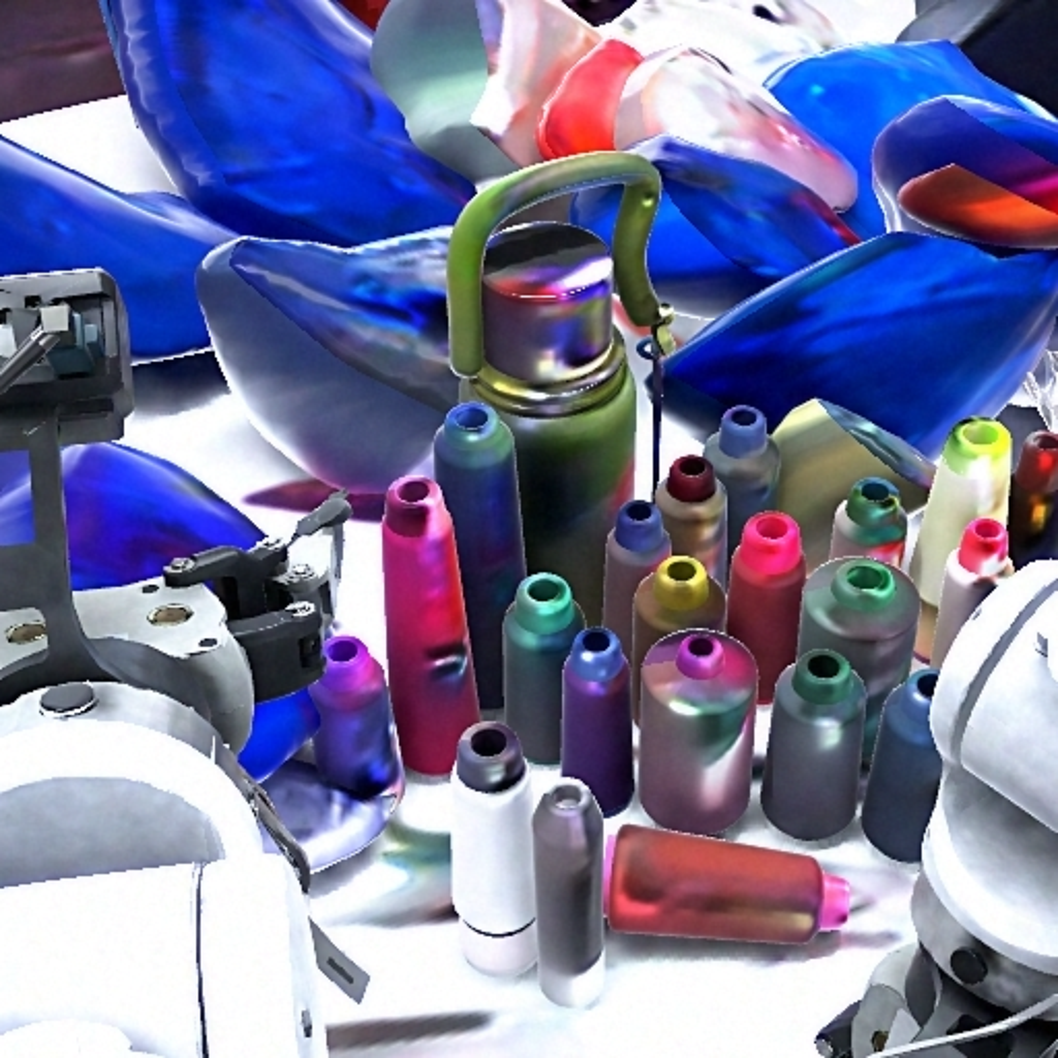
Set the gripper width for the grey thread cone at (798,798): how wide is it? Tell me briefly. About 4.3 cm, judging by the image.
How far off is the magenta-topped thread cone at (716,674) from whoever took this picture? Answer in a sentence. The magenta-topped thread cone at (716,674) sits about 84.5 cm away.
